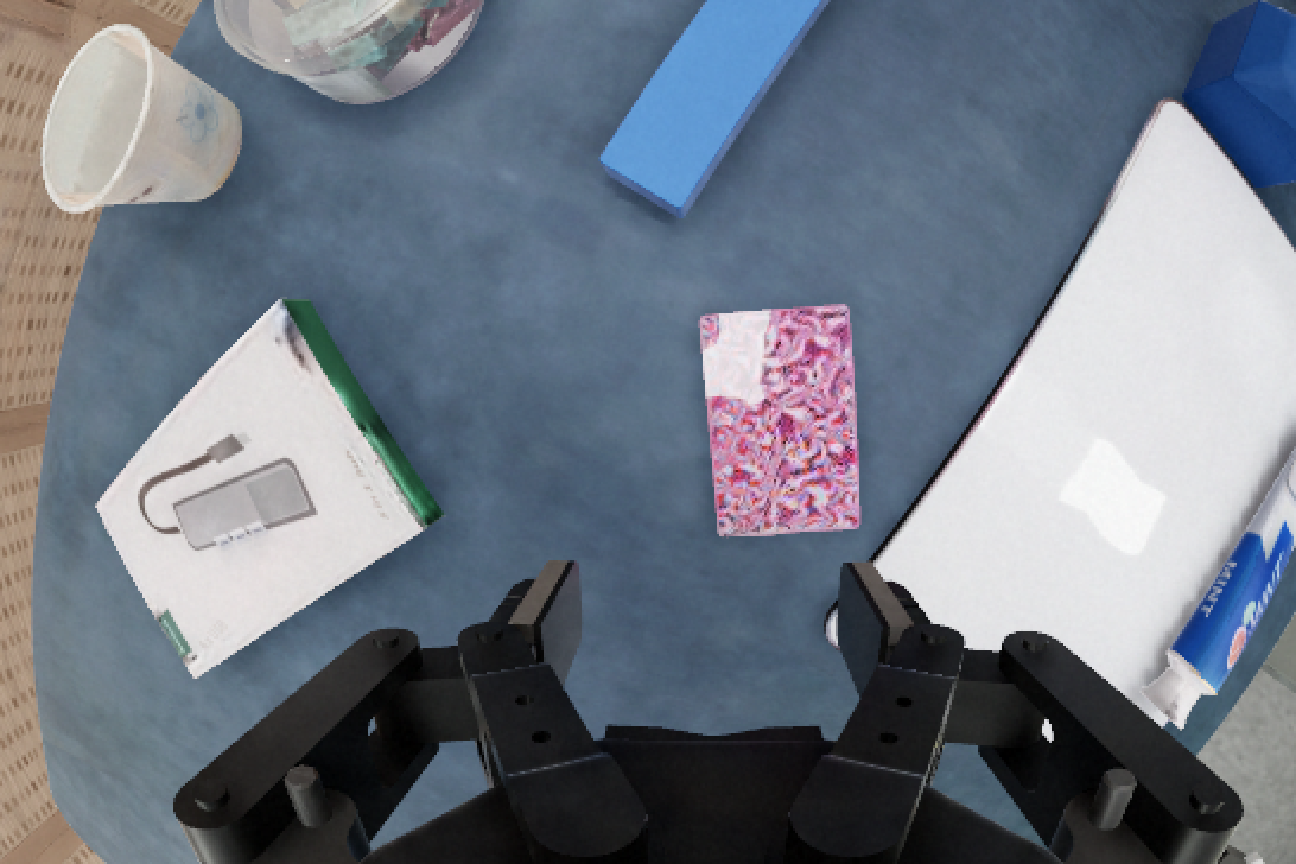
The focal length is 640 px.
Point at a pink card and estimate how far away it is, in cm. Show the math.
Pixel: (808, 478)
Edges: (773, 308), (790, 531)
Apparent size = √((790 − 773)² + (531 − 308)²) = 224 px
Physical size ≈ 8.6 cm
Distance = focal length × physical size ÷ apparent size = 640 × 8.6 ÷ 224 = 24.6 cm
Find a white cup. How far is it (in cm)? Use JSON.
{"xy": [136, 112], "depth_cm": 19.0}
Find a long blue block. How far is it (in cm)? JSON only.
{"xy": [653, 160], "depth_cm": 20.3}
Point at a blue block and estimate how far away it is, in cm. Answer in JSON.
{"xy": [1249, 72], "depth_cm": 16.4}
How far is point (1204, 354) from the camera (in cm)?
22.2
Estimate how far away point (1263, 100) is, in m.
0.166
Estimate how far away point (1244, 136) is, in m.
0.191
